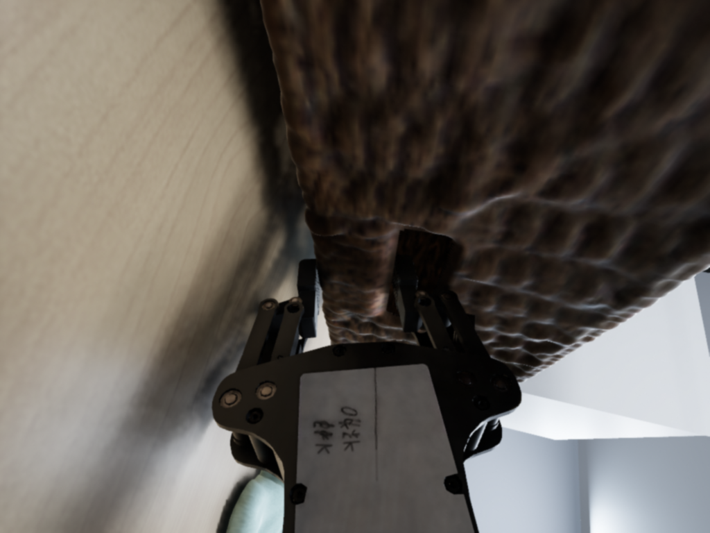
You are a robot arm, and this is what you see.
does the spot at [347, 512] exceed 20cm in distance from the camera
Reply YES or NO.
NO
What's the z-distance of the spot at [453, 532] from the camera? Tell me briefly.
It's about 7.8cm away.
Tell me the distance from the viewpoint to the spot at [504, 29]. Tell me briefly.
I'd say 6.7cm.
